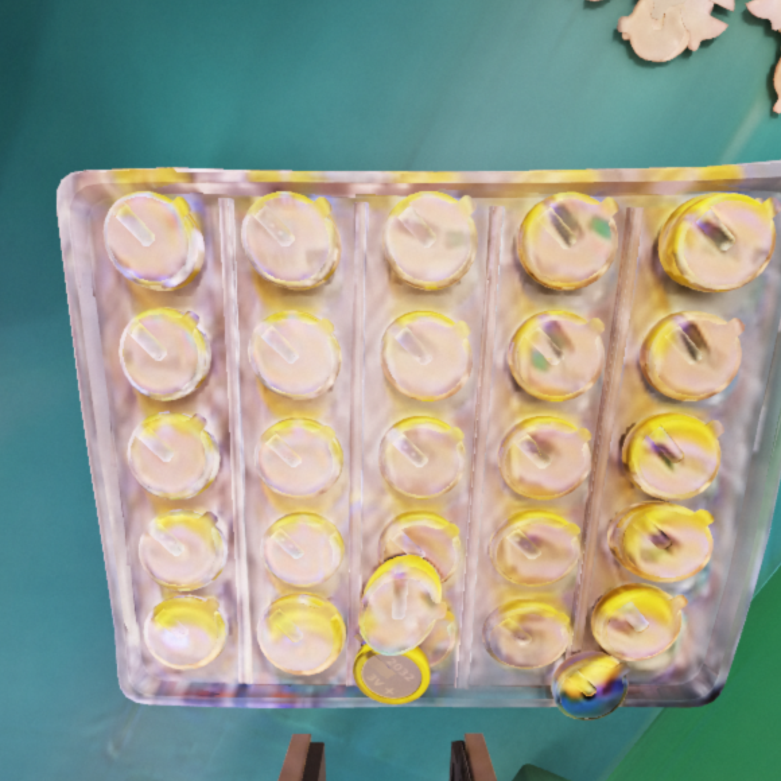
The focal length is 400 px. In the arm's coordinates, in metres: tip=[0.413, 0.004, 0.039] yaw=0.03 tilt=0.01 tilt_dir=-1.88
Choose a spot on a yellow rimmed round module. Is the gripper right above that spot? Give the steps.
Yellow rimmed round module: pixel (372, 677)
Where the gripper would land: (388, 684)
Gap right in the image ~ -0.005 m
Gap up in the image ~ 0.002 m
Image right, in the arm's axes = (cos(yaw), sin(yaw)) = (cos(0.03), sin(0.03)) = (1.000, 0.030)
Image up, in the arm's axes = (-sin(yaw), cos(yaw)) = (-0.030, 1.000)
Move = gap right * image right + gap up * image up = -0.005 * (1.000, 0.030) + 0.002 * (-0.030, 1.000) = (-0.005, 0.002) m
New position = tip + move = (0.413, 0.004) + (-0.005, 0.002) = (0.408, 0.006) m
Distance to move = sqrt((-0.005)**2 + 0.002**2) = 0.005 m
Lined up (within 0.02 m)? 0.005 < 0.02, so yes
